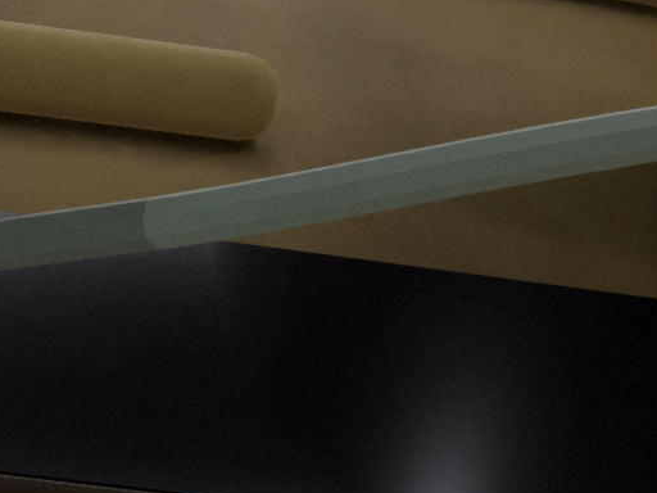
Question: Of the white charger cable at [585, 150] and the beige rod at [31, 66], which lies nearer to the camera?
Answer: The white charger cable

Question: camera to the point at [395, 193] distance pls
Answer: Approx. 22.8 cm

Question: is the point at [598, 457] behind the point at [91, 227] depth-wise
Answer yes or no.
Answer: Yes

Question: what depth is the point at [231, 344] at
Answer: Approx. 29.9 cm

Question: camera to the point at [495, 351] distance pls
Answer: Approx. 31.2 cm

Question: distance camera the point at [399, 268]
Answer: Approx. 33.3 cm

